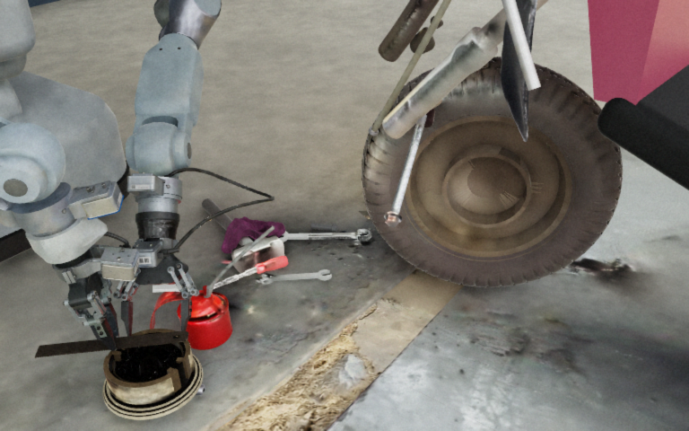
How much further away from here is the silver combination spanner at (356, 234) than the spot at pixel (640, 56)? Give it in millimeters. roughly 629 millimetres
How much further away from here is the spot at pixel (158, 52) than the spot at pixel (104, 231)? Give it in millimeters. roughly 260 millimetres
How much further away from here is the red handled screwdriver at (271, 266) than the olive beige cable at (388, 104)? Give it in millimeters. roughly 266 millimetres
How much further away from here is the spot at pixel (586, 196) than the spot at pixel (116, 185)? Give it in millimeters. roughly 198 millimetres
What distance is there between the spot at pixel (246, 262) and the olive beige cable at (388, 104)? Give it in millimeters. roughly 447 millimetres
I'd like the distance from the camera to the spot at pixel (495, 240). Give it in millimeters. roughly 1200 millimetres
